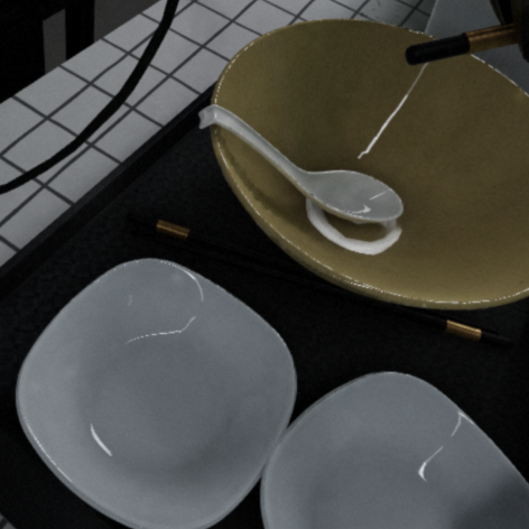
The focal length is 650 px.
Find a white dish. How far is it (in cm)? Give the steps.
Location: (192, 377)
Edges: (53, 319), (262, 475)
Apparent size = sqrt((262 - 53)^2 + (475 - 319)^2) = 261 px
Actual size: about 12.4 cm
Depth = focal length * actual size / apparent size = 650 * 12.4 / 261 = 30.9 cm
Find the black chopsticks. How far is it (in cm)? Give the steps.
Location: (374, 304)
Edges: (131, 232), (513, 345)
Apparent size = sqrt((513 - 131)^2 + (345 - 232)^2) = 398 px
Actual size: about 23.5 cm
Depth = focal length * actual size / apparent size = 650 * 23.5 / 398 = 38.4 cm
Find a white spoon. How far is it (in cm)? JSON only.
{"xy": [367, 195], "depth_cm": 42.9}
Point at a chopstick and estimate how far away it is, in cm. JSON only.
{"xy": [269, 260], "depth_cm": 39.5}
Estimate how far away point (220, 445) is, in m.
0.319
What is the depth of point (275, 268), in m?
0.400
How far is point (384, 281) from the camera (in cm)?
37.1
